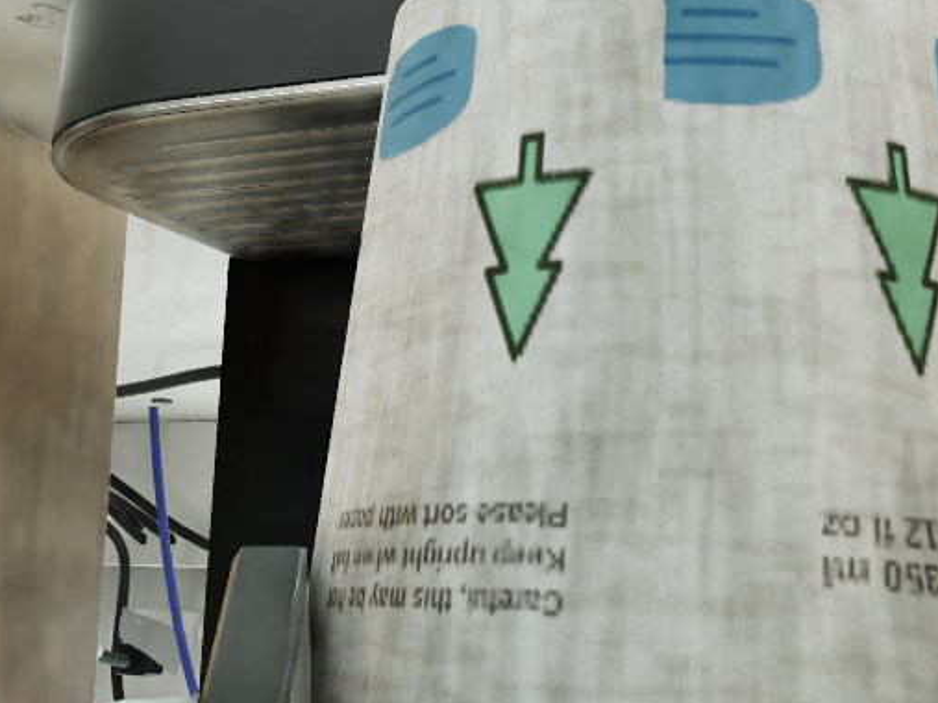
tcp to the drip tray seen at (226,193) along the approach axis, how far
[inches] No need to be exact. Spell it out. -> Eight inches.
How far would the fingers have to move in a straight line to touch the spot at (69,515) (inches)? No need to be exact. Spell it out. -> Thirteen inches.
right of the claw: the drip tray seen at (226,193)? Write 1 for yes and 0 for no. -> 0
